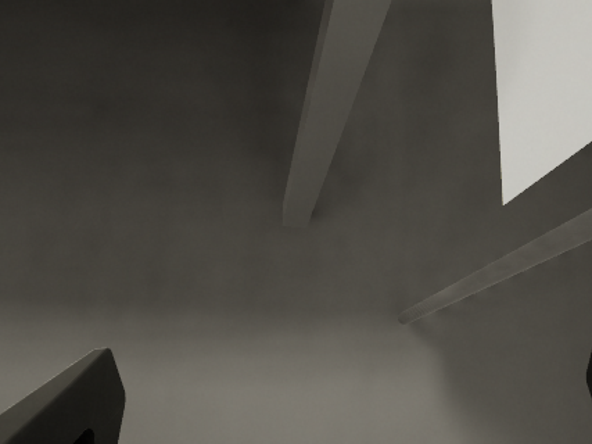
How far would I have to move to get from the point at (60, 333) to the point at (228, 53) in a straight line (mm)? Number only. 540
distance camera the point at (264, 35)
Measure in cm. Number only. 103.3
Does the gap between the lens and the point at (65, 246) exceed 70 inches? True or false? False
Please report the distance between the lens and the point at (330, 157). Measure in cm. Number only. 66.2
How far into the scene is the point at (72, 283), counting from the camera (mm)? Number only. 875
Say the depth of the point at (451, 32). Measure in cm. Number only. 107.3
